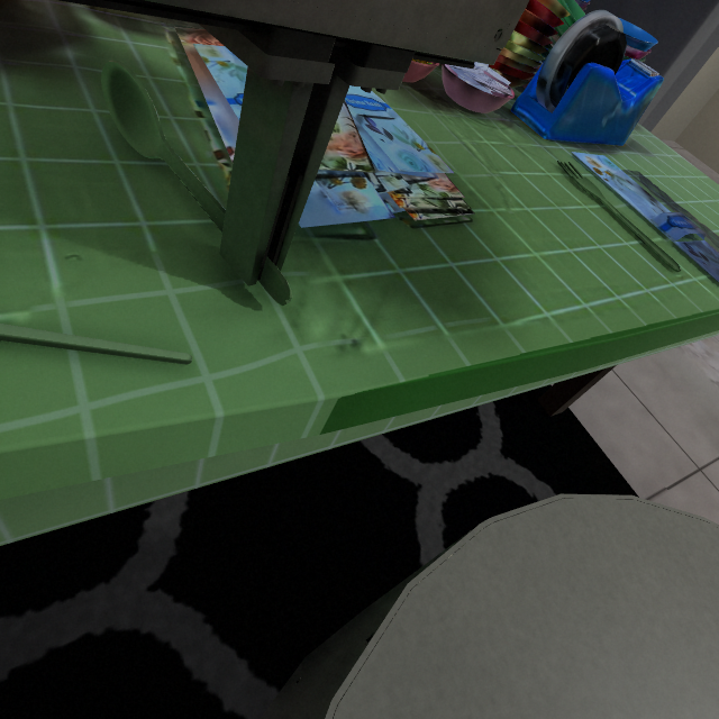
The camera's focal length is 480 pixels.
Of the green spoon at pixel (123, 88) and the blue floral packet at pixel (671, 227), which lies nearer to the camera?
the green spoon
Who's farther from the camera here, the surface at (118, 106) or the surface at (707, 521)?
the surface at (707, 521)
Estimate the camera's range to the green chopstick at pixel (157, 355). In centimeters, please. A rough figure will do.
about 18 cm
Distance, the blue floral packet at pixel (671, 227) to the green chopstick at pixel (157, 355)? In centimeters, please. A rough figure will do.
about 46 cm
distance camera the surface at (316, 123)
In centimeters, please. A rough figure will do.
about 17 cm
In this picture, how far from the camera is the blue tape dispenser at pixel (563, 105)? In centimeters, please. A rough figure will do.
about 49 cm
